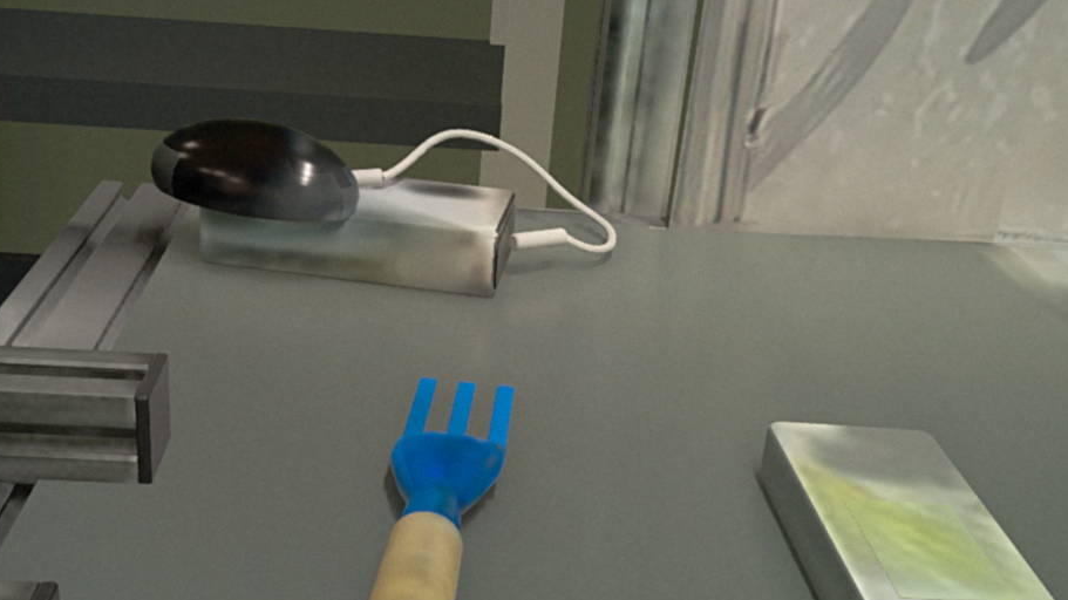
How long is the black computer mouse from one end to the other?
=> 0.085 m
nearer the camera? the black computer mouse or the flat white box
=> the flat white box
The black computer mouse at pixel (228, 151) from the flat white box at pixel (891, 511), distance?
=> 0.281 m
